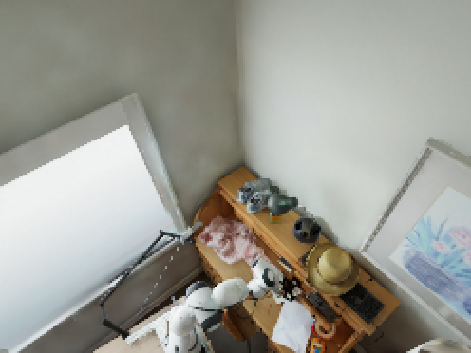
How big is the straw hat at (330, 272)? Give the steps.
Actual size ≈ 25.8 cm
Edge pixels: (321, 292), (343, 248)
Size in the image = √((343 − 321)² + (292 − 248)²) = 49 px
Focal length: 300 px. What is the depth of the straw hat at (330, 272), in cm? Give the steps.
Depth = focal length × actual size ÷ size in the image = 300 × 25.8 ÷ 49 = 158.0 cm
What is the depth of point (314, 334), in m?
1.838
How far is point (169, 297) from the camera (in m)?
2.775
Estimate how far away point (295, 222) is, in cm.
180.8
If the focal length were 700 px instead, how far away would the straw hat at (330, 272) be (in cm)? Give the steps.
Depth = focal length × actual size ÷ size in the image = 700 × 25.8 ÷ 49 = 368.6 cm
